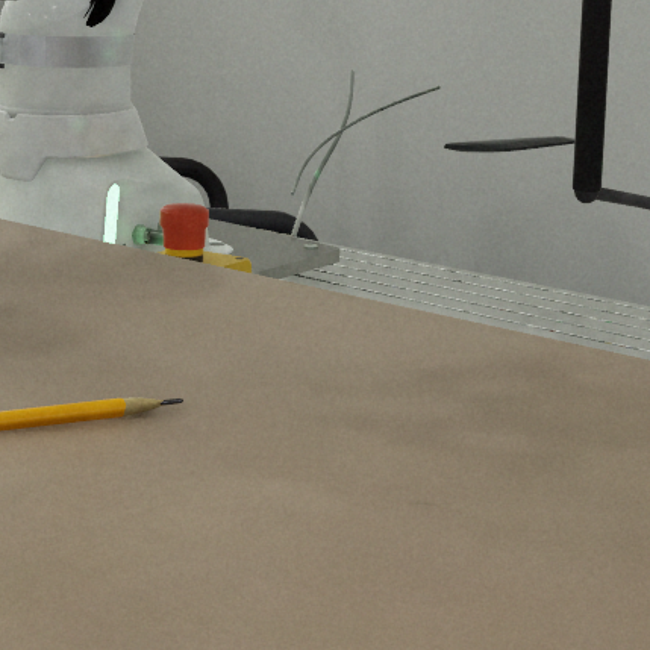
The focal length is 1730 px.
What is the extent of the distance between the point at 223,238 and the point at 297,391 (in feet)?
2.795

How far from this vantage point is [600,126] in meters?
1.265

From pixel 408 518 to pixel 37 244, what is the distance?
485 millimetres

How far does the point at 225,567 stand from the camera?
1.719 ft

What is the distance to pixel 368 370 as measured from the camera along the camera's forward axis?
0.749 metres

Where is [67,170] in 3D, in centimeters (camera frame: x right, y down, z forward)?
(-20.7, -12.4, 138.1)

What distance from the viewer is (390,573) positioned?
524 mm

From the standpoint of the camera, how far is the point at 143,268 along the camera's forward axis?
94.3 centimetres

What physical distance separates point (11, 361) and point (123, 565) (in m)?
0.243

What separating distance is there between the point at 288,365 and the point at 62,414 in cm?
12.8

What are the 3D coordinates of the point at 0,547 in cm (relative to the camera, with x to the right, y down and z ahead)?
(-9.9, 6.8, 53.2)

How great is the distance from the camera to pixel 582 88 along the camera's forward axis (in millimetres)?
1260

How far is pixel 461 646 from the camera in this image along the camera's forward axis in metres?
0.476

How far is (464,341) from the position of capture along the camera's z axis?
0.804m

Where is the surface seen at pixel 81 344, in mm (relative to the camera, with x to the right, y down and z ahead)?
(-110, 9, 777)

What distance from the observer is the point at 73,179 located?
4.535 ft
